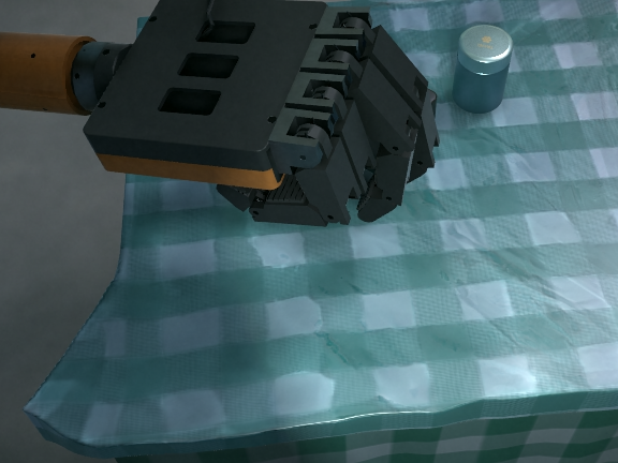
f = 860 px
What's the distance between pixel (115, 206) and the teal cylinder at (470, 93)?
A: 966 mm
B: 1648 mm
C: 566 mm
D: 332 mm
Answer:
A
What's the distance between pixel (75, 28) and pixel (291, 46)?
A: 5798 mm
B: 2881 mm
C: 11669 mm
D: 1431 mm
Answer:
D
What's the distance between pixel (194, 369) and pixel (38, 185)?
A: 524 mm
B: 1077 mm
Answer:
B
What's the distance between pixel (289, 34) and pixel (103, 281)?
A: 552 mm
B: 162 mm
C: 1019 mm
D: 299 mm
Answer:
C
